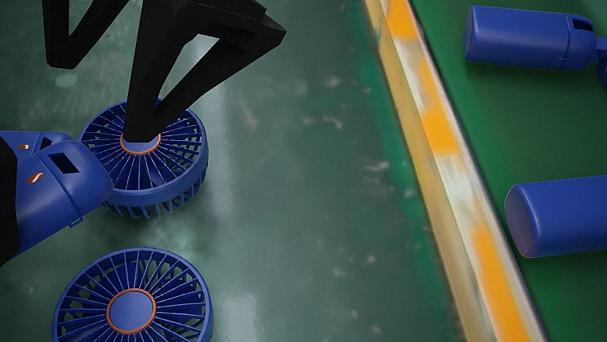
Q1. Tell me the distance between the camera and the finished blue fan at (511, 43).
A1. 18.6 inches

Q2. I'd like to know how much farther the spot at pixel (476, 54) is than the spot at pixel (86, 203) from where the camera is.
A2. 6.8 inches

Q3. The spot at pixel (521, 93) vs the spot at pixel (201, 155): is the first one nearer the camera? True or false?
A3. false

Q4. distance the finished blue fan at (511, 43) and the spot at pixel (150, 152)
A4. 10.5 inches

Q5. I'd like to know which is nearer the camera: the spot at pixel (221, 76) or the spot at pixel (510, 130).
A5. the spot at pixel (221, 76)

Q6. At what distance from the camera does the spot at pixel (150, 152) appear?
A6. 16.6 inches

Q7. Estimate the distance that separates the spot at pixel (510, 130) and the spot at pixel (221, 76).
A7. 10.2 inches

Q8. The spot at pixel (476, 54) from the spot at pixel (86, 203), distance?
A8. 12.0 inches

